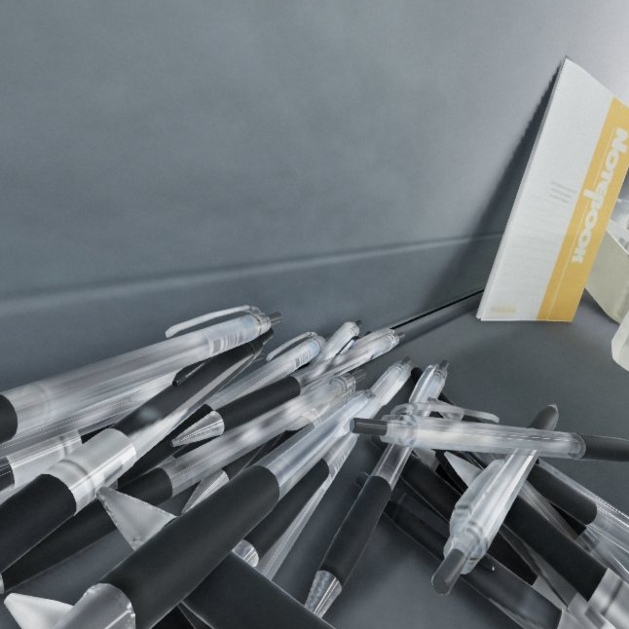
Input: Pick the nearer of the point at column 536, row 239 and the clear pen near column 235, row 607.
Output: The clear pen near column 235, row 607.
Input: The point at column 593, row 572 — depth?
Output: Approx. 10.9 cm.
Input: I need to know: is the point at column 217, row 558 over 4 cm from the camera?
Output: Yes.
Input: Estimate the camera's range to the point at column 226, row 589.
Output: Approx. 7.1 cm.
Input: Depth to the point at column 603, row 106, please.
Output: Approx. 28.2 cm.
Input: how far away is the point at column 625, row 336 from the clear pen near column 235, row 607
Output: Approx. 18.9 cm.
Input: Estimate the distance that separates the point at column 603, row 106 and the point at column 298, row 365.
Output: Approx. 31.3 cm.
